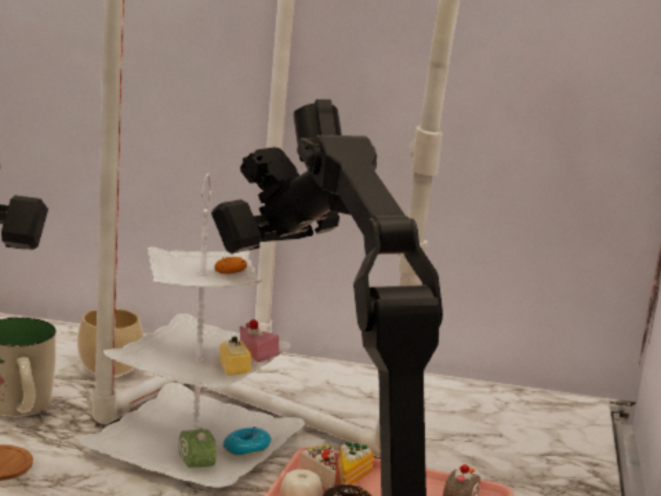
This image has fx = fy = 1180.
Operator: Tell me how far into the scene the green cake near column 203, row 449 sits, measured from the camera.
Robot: 5.2 feet.
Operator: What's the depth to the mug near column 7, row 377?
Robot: 5.5 feet.
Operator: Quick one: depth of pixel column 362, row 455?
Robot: 5.2 feet.
